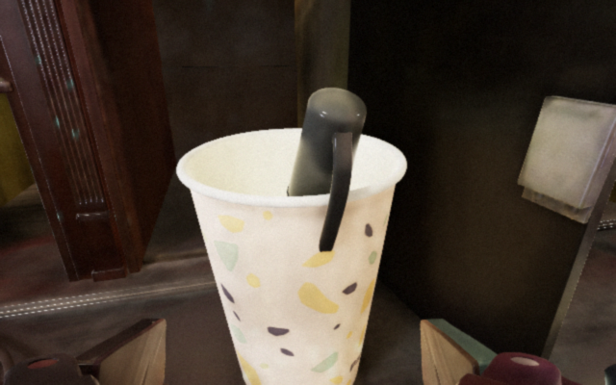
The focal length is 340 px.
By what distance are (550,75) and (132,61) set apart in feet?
0.931

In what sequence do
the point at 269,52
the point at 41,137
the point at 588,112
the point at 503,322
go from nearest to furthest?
1. the point at 588,112
2. the point at 503,322
3. the point at 41,137
4. the point at 269,52

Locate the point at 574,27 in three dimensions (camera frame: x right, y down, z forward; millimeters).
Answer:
(80, -50, 102)

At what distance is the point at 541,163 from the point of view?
11.1 centimetres

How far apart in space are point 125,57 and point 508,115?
0.259 meters

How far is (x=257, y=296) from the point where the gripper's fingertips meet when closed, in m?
0.023

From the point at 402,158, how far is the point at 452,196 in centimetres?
4.7

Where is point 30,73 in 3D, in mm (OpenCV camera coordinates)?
(-147, -63, 179)

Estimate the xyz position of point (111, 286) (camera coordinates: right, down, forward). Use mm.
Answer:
(-130, 62, 223)

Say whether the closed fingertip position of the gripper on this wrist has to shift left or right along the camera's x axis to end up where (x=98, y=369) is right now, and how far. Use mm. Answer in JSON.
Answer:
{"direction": "left", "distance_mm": 43}

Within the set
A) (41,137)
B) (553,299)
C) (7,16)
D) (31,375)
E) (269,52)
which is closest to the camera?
(31,375)

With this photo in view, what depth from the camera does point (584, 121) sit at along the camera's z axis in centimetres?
9.9

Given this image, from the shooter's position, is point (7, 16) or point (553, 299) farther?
point (7, 16)

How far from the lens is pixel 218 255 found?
119 mm

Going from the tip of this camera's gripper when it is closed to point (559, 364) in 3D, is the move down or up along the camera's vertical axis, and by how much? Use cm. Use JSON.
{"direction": "down", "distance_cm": 3.4}

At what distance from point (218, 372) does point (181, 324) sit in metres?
0.043

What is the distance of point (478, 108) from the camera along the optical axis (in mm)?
137

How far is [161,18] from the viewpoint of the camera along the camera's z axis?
397 mm

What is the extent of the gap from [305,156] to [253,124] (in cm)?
38.0

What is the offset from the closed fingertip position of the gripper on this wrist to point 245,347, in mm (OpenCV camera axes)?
(-21, 10, 14)

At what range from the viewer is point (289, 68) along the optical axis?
17.43 inches

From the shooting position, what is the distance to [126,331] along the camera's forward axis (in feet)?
0.320

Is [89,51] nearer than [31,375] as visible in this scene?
No

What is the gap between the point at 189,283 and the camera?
0.228 metres

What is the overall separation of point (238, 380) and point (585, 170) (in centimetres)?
16.5

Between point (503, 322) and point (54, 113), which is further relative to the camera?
point (54, 113)

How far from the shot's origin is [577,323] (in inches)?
7.83
